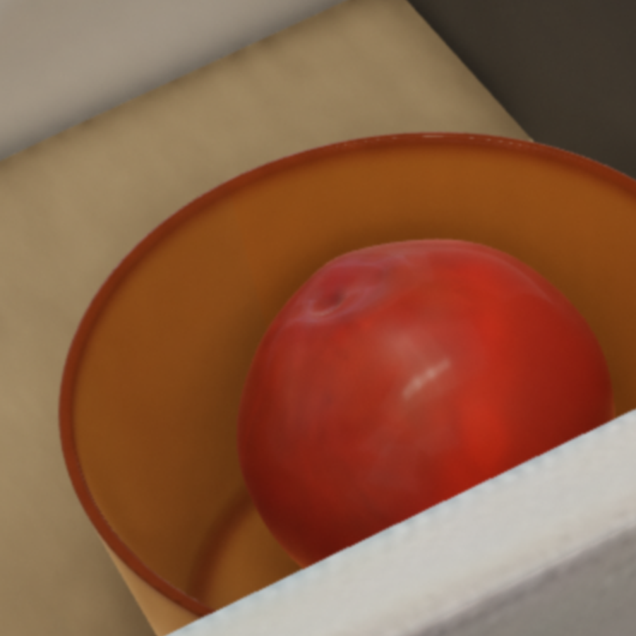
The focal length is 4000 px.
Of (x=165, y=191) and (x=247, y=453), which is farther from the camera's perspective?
(x=165, y=191)

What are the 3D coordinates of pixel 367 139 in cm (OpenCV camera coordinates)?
(0.6, -2.1, 48.3)

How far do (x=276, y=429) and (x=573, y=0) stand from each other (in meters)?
0.08

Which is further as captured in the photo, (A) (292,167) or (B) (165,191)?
(B) (165,191)

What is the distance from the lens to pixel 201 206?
18.84 inches

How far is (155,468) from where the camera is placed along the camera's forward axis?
0.48m

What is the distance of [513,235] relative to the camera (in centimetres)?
48.8

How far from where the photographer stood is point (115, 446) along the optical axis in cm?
47.1

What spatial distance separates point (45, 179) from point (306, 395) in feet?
0.32

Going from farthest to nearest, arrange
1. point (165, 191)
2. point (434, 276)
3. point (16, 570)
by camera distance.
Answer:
point (165, 191) > point (16, 570) > point (434, 276)

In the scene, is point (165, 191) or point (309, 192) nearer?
point (309, 192)

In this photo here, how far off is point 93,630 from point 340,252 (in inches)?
2.18

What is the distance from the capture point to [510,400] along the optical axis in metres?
0.46

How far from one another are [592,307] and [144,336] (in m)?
0.06

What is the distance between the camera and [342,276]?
46.9 cm

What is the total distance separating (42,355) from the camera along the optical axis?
52.3 centimetres

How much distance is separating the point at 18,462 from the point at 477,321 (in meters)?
0.08

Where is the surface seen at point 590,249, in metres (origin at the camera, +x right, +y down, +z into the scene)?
(0.033, -0.008, 0.483)

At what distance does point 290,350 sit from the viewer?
1.524ft

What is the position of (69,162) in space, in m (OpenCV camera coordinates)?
(-0.034, -0.021, 0.548)

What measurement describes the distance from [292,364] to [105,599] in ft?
0.16

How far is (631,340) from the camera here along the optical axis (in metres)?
0.48

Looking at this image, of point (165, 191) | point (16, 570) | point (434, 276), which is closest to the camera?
point (434, 276)
